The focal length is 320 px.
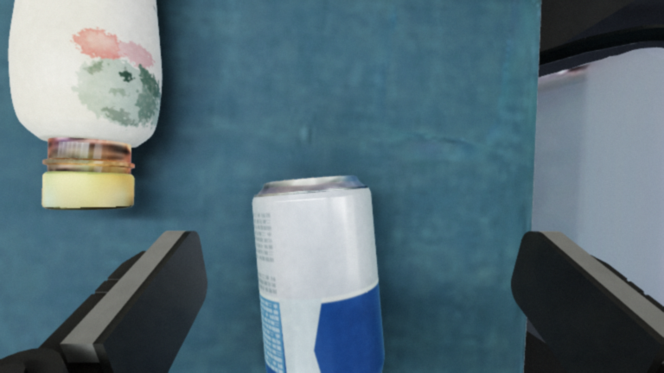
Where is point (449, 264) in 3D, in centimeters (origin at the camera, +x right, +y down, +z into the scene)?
(7.8, 5.2, 21.5)

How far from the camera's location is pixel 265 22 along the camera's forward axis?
212mm

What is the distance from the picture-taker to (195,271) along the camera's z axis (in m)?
0.083

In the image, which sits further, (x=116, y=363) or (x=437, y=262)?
(x=437, y=262)

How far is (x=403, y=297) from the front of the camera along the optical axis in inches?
8.40

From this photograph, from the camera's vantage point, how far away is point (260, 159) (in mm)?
210

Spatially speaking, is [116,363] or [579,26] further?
[579,26]

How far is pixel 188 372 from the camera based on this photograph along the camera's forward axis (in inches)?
8.11

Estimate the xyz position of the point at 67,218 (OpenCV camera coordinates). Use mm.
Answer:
(-167, 20, 204)

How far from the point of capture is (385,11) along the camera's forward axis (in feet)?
0.707

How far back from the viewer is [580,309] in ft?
0.214

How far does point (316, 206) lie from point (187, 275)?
0.074 m

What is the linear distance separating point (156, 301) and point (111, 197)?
12.6 centimetres

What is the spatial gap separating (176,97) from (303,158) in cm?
9.1

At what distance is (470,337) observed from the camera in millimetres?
215

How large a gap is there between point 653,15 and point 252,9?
15.95 inches
